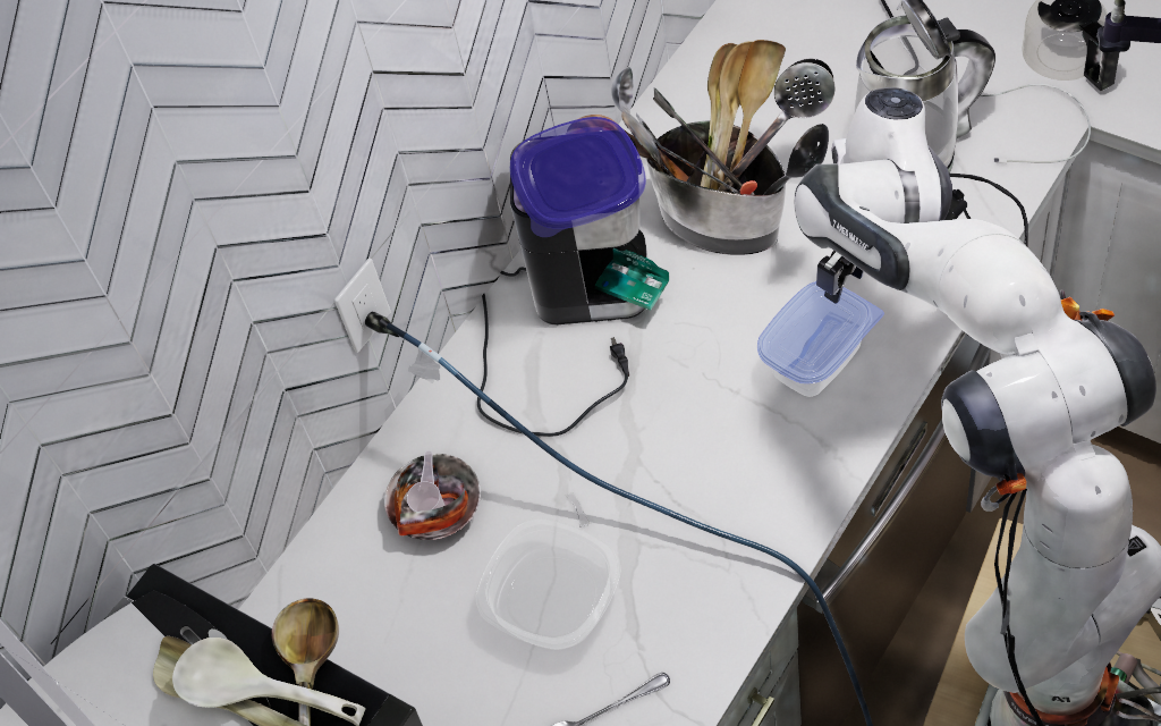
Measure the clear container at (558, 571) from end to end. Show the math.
Real size ≈ 17.0 cm
Opposite edges: (520, 639), (576, 527)
Apparent size = √((576 - 520)² + (639 - 527)²) = 125 px
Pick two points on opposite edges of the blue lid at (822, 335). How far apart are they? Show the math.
Real size ≈ 11.7 cm
Opposite edges: (785, 304), (847, 357)
Apparent size = √((847 - 785)² + (357 - 304)²) = 82 px
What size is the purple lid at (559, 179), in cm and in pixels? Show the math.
Real size ≈ 17.1 cm
Opposite edges: (518, 196), (635, 149)
Apparent size = √((635 - 518)² + (196 - 149)²) = 126 px
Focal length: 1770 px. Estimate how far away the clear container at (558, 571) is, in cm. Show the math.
Distance from the camera = focal length × real size / apparent size = 1770 × 17.0 / 125 = 240.7 cm
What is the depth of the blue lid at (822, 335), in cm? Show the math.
Distance from the camera = focal length × real size / apparent size = 1770 × 11.7 / 82 = 252.5 cm
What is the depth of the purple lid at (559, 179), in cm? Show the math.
Distance from the camera = focal length × real size / apparent size = 1770 × 17.1 / 126 = 240.2 cm
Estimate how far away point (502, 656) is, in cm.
229.0
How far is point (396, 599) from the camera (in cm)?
235.4
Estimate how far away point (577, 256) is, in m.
2.437
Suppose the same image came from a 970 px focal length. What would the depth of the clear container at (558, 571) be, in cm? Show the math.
Distance from the camera = focal length × real size / apparent size = 970 × 17.0 / 125 = 131.9 cm
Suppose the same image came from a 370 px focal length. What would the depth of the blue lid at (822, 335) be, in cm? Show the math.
Distance from the camera = focal length × real size / apparent size = 370 × 11.7 / 82 = 52.8 cm
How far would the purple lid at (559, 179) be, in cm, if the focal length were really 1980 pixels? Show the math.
Distance from the camera = focal length × real size / apparent size = 1980 × 17.1 / 126 = 268.7 cm
